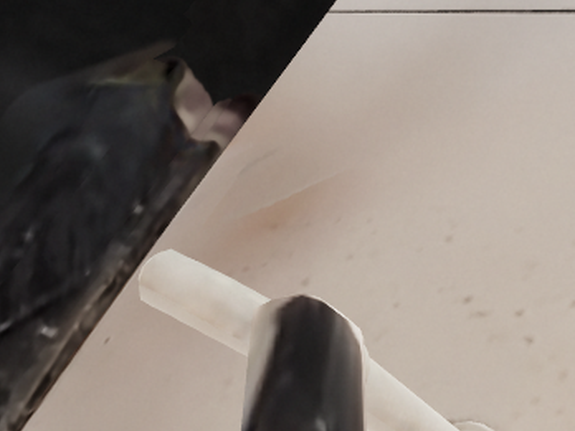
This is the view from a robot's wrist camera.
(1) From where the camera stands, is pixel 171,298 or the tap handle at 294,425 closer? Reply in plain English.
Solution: Looking at pixel 171,298 and the tap handle at 294,425, what sits nearer the lens is the tap handle at 294,425.
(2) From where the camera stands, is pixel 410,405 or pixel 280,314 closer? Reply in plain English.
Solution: Looking at pixel 410,405 and pixel 280,314, what sits nearer the lens is pixel 280,314.
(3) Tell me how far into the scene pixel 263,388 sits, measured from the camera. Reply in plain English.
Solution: The distance from the camera to pixel 263,388 is 106 millimetres.
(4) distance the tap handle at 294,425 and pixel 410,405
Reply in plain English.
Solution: distance from the tap handle at 294,425 to pixel 410,405 is roughly 72 millimetres
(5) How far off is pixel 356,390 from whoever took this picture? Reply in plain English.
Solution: In this image, the depth of pixel 356,390 is roughly 116 millimetres.
